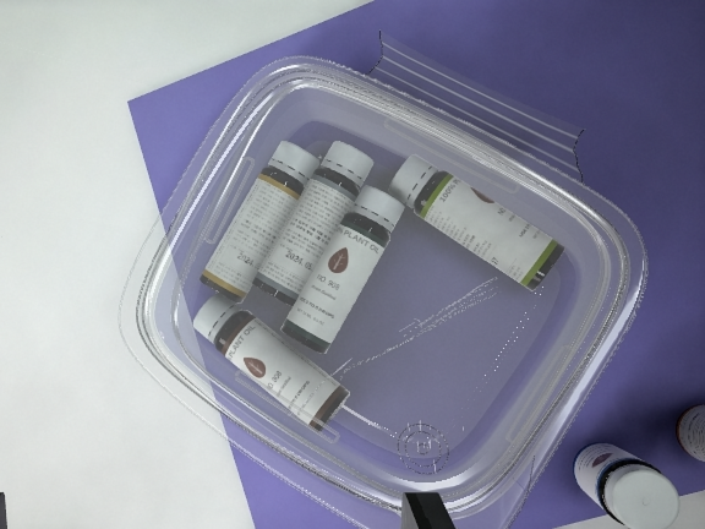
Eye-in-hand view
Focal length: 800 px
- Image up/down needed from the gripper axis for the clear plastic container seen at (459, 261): Up.
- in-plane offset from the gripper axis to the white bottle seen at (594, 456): Right 15.1 centimetres; down 5.4 centimetres.
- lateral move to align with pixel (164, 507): Left 2.8 centimetres.
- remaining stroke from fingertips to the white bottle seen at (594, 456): 12.5 centimetres.
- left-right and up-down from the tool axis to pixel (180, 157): Left 2.1 centimetres; up 5.2 centimetres.
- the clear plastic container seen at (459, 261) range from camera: 31.0 centimetres.
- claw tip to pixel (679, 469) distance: 25.0 centimetres.
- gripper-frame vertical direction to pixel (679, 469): Down.
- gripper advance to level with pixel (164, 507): 18.5 centimetres.
